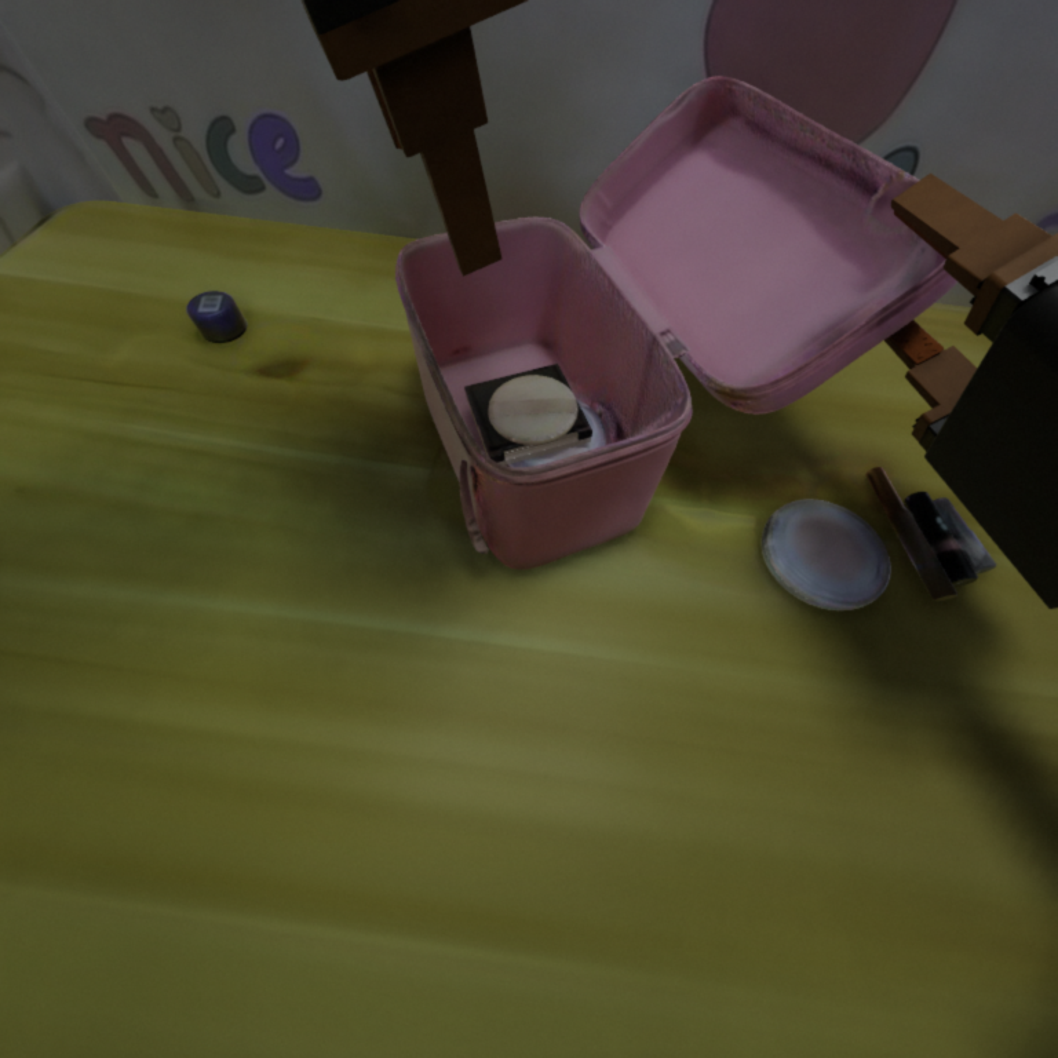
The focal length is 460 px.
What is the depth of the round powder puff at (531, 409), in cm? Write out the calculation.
Real size: about 5.7 cm
Edge pixels: (487, 409), (578, 409)
Size in the image = 578 - 487 = 91 px
Depth = focal length * real size / size in the image = 460 * 5.7 / 91 = 28.8 cm
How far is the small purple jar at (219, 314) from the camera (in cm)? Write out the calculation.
Real size: about 3.4 cm
Edge pixels: (198, 329), (236, 303)
Size in the image = sqrt((236 - 198)^2 + (329 - 303)^2) = 46 px
Depth = focal length * real size / size in the image = 460 * 3.4 / 46 = 34.0 cm
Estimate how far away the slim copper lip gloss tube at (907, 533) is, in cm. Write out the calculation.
Real size: about 9.5 cm
Edge pixels: (870, 469), (946, 599)
Size in the image = sqrt((946 - 870)^2 + (599 - 469)^2) = 151 px
Depth = focal length * real size / size in the image = 460 * 9.5 / 151 = 28.9 cm
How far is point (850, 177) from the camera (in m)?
0.229
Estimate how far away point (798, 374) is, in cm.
21.6
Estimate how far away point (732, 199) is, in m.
0.275
